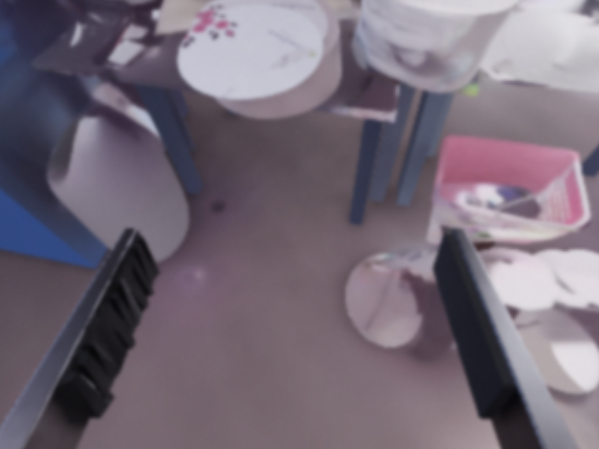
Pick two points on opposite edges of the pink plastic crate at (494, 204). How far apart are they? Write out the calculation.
True size ≈ 33.9 cm
Edges: (434, 189), (585, 189)
Size in pixels = 585 - 434 = 151 px
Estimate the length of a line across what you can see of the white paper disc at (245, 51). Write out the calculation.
True size ≈ 19.5 cm
Edges: (178, 51), (322, 51)
Size in pixels = 322 - 178 = 144 px
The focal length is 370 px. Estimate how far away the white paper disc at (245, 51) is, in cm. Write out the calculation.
Depth = focal length · true size / size in pixels = 370 · 19.5 / 144 = 50.1 cm
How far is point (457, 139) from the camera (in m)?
0.915
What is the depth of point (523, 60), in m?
0.579
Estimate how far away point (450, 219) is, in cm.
84.9
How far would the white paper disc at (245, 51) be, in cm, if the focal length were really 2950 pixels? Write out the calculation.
Depth = focal length · true size / size in pixels = 2950 · 19.5 / 144 = 399.5 cm
